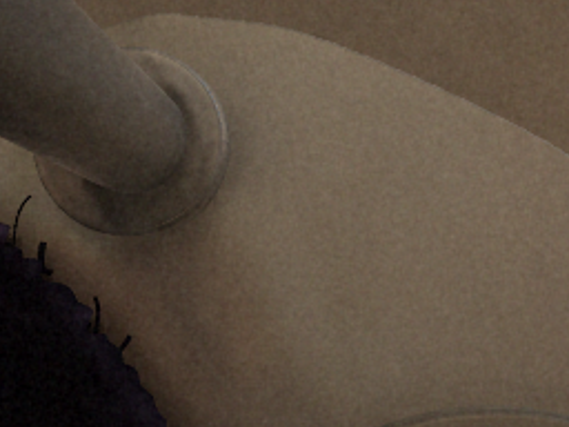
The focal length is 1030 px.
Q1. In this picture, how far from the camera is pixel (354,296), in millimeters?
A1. 220 mm.

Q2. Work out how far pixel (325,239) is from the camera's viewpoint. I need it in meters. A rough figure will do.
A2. 0.22 m.

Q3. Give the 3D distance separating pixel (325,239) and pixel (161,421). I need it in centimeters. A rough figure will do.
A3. 5 cm.

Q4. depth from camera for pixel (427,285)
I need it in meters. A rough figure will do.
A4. 0.22 m.

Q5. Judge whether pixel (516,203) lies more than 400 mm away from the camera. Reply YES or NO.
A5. NO.

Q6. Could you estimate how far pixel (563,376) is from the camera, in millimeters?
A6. 213 mm.

